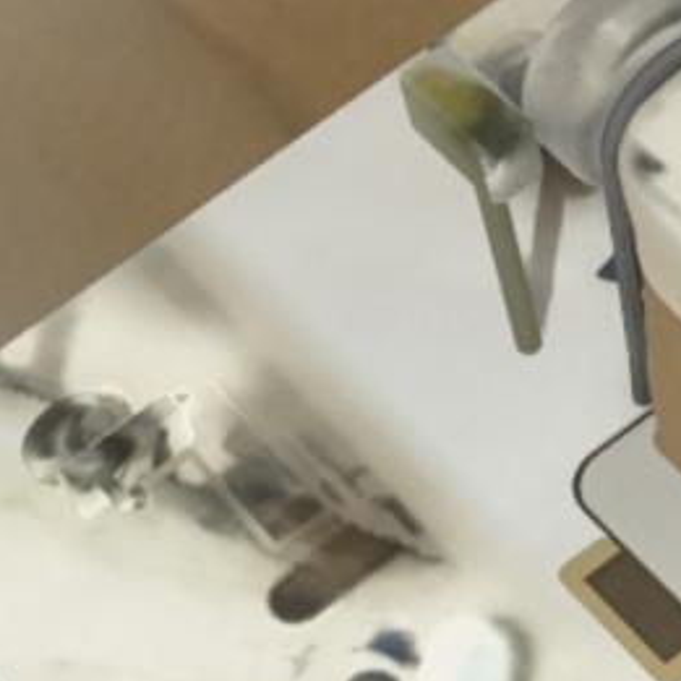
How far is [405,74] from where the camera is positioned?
1254 millimetres

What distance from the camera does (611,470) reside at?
133.7 cm

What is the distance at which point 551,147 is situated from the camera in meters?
1.243

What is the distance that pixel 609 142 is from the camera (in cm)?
121.2

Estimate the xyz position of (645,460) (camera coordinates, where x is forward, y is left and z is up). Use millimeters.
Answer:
(1336, -129, -51)

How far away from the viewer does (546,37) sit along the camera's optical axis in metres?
1.223

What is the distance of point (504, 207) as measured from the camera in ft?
4.252

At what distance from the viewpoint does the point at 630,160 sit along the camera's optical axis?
46.09 inches

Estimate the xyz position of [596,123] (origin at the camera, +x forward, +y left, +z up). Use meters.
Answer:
(1.217, -0.099, 0.083)

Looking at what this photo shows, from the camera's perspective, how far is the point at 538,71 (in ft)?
4.023

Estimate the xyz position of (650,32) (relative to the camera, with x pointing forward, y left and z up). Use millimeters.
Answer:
(1205, -119, 118)

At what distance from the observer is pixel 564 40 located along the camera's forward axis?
121.7cm
